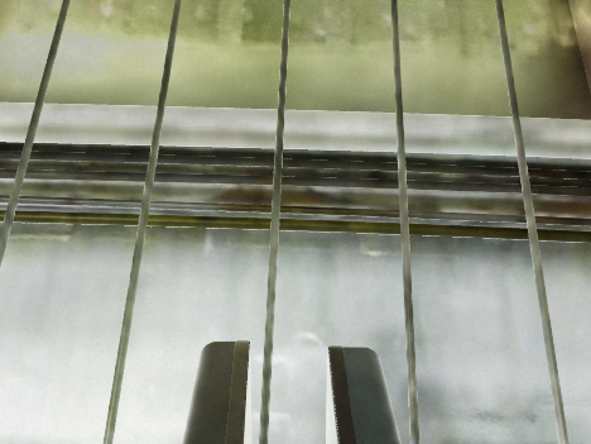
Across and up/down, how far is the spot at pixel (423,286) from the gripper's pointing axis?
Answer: 4.0 cm right, 2.1 cm down
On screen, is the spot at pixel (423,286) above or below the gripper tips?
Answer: above
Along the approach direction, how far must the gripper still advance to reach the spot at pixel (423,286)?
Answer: 9.1 cm
